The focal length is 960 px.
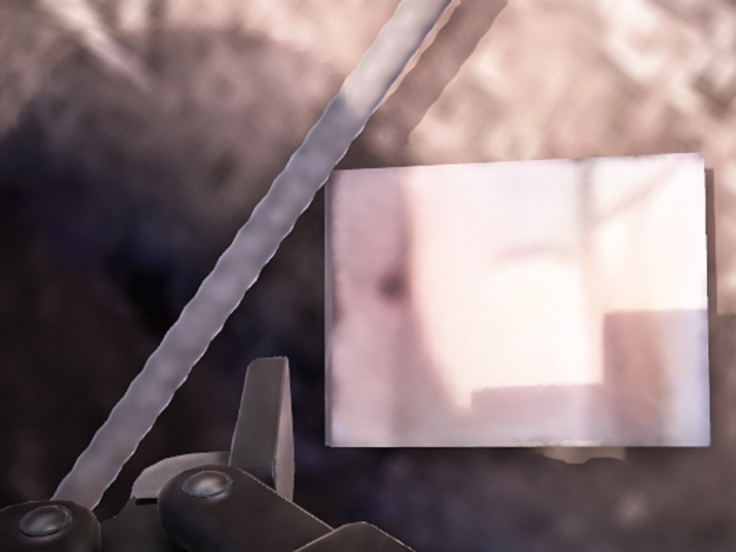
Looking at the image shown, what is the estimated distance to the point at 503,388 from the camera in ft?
0.589

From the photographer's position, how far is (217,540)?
103mm

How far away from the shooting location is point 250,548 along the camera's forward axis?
0.331ft

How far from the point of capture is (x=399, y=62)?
0.607 ft

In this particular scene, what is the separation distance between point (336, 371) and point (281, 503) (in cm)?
7.1

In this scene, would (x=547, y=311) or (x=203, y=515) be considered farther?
(x=547, y=311)

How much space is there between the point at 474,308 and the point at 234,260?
47 millimetres

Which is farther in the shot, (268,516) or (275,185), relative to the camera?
(275,185)

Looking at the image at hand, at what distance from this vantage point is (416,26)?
18.4cm

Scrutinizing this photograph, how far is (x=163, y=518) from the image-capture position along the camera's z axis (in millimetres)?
111

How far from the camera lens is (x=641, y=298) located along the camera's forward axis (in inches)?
7.18

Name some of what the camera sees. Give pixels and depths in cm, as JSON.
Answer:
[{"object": "long grey rod", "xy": [325, 152], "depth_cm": 18.4}]

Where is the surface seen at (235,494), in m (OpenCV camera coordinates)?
(-0.015, 0.025, 0.111)

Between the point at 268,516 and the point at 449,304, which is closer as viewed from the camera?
the point at 268,516

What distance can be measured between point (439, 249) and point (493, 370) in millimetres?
25

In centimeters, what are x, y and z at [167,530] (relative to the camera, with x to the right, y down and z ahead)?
(-2.3, 2.9, 11.0)

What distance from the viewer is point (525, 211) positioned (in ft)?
0.606

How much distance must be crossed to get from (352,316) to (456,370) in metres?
0.022
